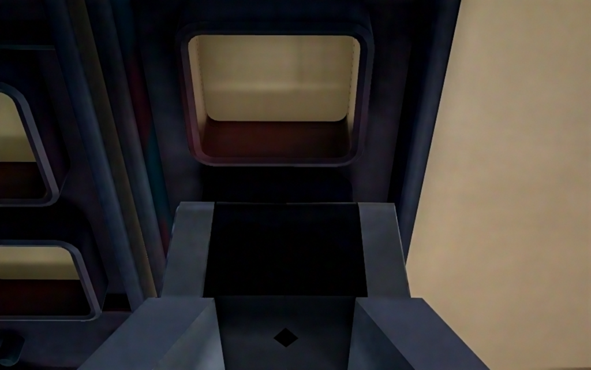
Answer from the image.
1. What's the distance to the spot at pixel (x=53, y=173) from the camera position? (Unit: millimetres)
approximately 101 mm
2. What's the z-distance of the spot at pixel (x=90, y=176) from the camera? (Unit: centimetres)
approximately 11.1 cm
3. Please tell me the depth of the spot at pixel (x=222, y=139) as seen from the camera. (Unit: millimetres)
approximately 102 mm
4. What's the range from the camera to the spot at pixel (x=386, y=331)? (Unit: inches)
approximately 2.6 in
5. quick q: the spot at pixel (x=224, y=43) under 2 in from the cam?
nope
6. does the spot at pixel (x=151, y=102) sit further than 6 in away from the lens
nope
